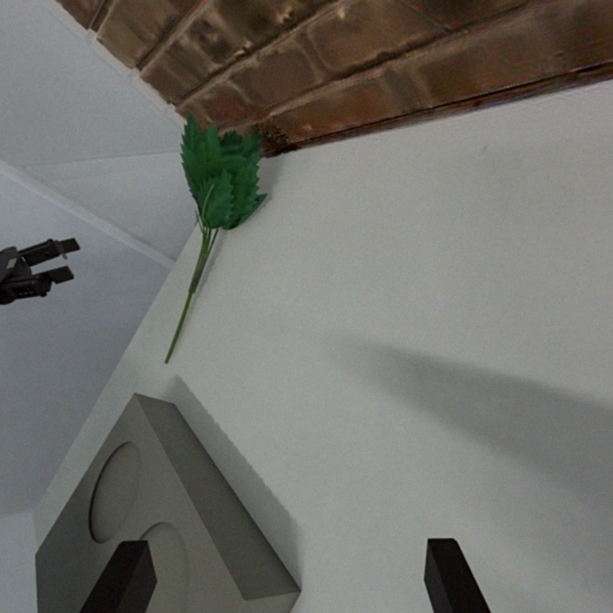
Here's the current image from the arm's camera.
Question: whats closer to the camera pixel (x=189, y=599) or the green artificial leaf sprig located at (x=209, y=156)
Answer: Pixel (x=189, y=599) is nearer.

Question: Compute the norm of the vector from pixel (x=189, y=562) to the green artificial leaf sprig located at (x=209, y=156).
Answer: Close to 40.1 cm.

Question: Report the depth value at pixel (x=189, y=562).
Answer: Roughly 22.0 cm.

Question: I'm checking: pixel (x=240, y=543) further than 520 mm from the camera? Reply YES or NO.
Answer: NO

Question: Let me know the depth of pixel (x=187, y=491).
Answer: 25.0 cm or so.

